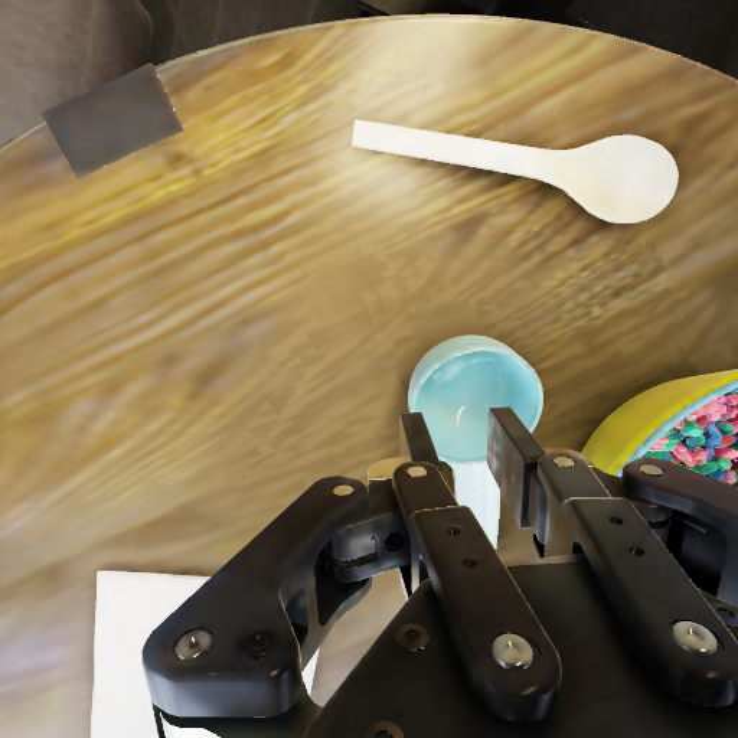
What distance separates the spot at pixel (3, 241) from the camera? A rough figure will do. -> 9 inches.
How far does the camera sit from the spot at pixel (32, 509)? A rough figure will do. -> 10 inches.
What's the camera depth reading for the white spoon at (611, 175)? A rough figure will do. -> 9 inches.
What depth would a depth sensor at the camera report for the yellow bowl at (617, 427)? A rough figure will do. -> 9 inches.
Please determine how far apart the white spoon at (611, 175) and the yellow bowl at (617, 427) are. A rough figure will do. -> 5 inches.
Estimate depth: the spot at pixel (565, 721). A rough figure will do. -> 3 inches.
Say whether the spot at pixel (196, 366) sits closer to the lens than the spot at pixel (369, 48) does. (Y/N) -> N.
Under 7 inches from the camera, the spot at pixel (482, 438)? (Y/N) -> N.
